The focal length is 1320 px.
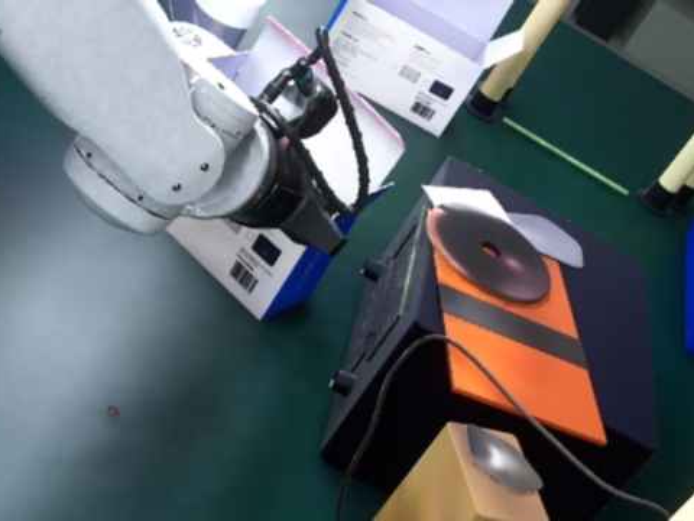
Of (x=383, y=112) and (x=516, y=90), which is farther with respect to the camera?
(x=516, y=90)

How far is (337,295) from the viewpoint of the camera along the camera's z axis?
1.19 metres

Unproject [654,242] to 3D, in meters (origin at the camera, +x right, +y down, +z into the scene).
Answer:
(0.371, -0.022, 1.596)

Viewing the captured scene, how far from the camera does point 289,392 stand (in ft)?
3.47

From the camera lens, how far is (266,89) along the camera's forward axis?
0.85m

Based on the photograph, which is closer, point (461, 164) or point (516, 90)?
point (461, 164)

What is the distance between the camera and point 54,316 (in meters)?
0.99

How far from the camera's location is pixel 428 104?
150.6 cm

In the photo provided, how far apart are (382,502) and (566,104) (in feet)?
2.98

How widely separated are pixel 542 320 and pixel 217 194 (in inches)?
12.07

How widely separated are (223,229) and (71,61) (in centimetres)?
43.9

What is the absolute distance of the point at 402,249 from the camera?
1.12 metres

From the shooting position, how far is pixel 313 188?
3.007 ft

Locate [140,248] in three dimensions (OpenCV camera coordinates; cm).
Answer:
(-17.2, -1.0, 110.3)

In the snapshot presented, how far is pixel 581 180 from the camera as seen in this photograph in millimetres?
1629

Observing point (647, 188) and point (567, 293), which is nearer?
point (567, 293)

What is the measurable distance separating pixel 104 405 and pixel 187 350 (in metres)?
0.10
